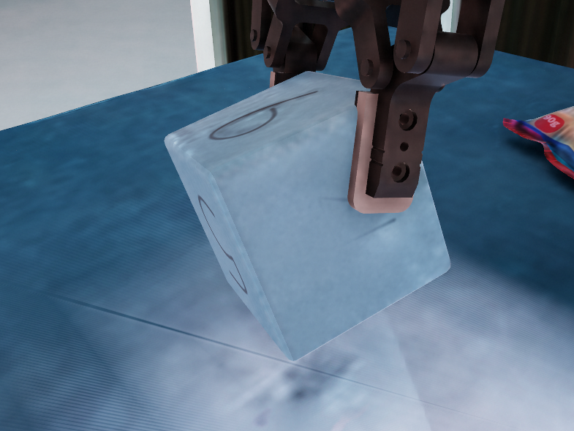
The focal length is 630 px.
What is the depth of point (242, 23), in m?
1.21
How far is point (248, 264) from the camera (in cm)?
19.3
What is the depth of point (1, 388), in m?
0.26
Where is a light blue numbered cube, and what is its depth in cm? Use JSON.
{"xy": [345, 257], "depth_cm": 20.4}
